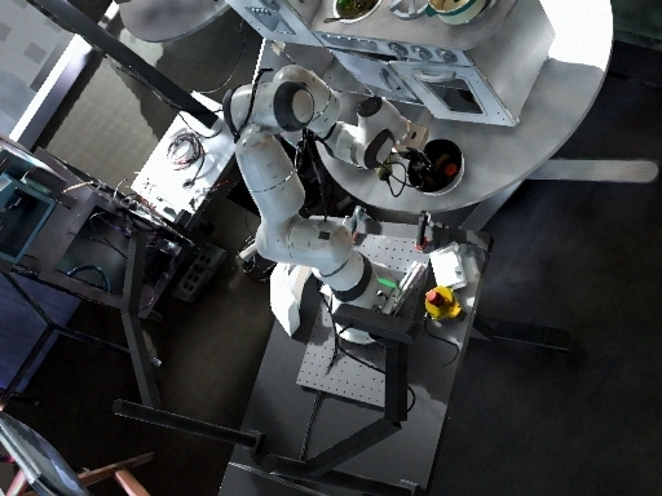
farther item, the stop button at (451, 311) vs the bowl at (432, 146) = bowl
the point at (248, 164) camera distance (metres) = 1.55
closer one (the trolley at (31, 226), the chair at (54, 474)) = chair
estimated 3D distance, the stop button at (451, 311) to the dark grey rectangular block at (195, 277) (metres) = 2.04
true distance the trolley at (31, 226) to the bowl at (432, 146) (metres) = 1.69
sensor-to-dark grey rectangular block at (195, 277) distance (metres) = 3.61
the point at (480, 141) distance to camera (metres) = 2.14
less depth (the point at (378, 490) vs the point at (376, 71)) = point at (378, 490)
